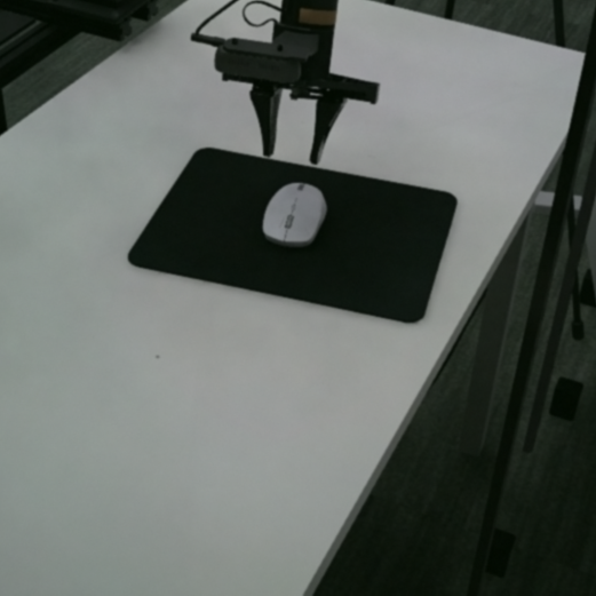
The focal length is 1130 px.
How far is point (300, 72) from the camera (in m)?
1.098
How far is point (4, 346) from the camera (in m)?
1.053
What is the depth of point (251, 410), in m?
1.005
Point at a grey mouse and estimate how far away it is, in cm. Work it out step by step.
Location: (281, 225)
Edges: (269, 202), (319, 227)
Span in pixels = √((319 − 269)² + (227 − 202)²) = 56 px
Actual span ≈ 6.0 cm
Distance = focal length × actual span ÷ span in pixels = 1130 × 6.0 ÷ 56 = 121.1 cm
